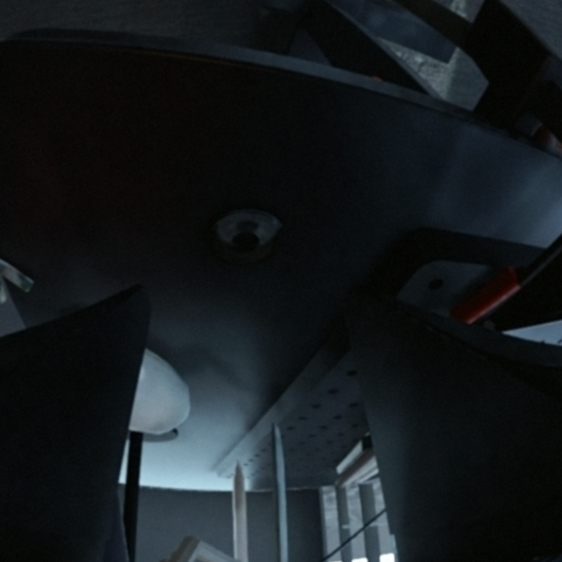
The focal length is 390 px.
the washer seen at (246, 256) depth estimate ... 5.0 inches
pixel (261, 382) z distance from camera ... 8.7 inches
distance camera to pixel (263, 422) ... 10.9 inches
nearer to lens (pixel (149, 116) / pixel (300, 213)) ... Pixel (149, 116)
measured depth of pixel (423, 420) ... 2.7 inches
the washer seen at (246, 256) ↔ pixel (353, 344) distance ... 1.8 inches
